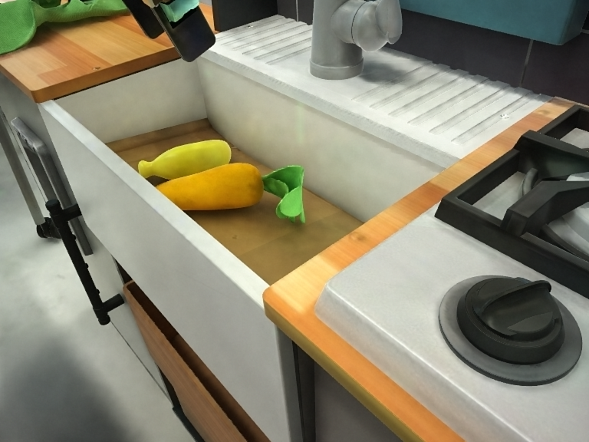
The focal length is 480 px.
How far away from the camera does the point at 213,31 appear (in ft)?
1.709

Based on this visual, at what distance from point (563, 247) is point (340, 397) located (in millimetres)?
131

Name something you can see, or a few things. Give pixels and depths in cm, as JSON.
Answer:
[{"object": "toy carrot", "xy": [226, 183], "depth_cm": 38.9}, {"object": "grey wheeled furniture", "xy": [41, 221], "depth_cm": 110.8}, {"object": "tap lever", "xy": [373, 18], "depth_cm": 35.6}, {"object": "stove knob", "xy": [490, 309], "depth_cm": 17.0}]

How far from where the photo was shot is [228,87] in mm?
487

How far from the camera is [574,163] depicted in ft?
0.783

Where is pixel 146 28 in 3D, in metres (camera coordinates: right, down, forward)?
(-0.090, -0.118, 0.295)

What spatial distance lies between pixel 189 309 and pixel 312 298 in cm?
15.0

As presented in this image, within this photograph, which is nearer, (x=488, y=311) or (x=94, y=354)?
(x=488, y=311)

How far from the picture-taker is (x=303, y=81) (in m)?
0.406

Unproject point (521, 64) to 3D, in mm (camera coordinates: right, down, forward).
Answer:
(172, -118, 367)

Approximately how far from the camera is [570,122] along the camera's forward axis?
0.941 ft

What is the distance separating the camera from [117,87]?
46.8 cm

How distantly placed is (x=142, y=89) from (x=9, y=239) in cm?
89.3

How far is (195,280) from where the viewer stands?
0.297 m

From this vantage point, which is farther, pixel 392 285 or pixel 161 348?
pixel 161 348

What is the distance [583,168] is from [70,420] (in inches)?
32.93

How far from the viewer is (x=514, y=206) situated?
207mm

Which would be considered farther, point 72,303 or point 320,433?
point 72,303
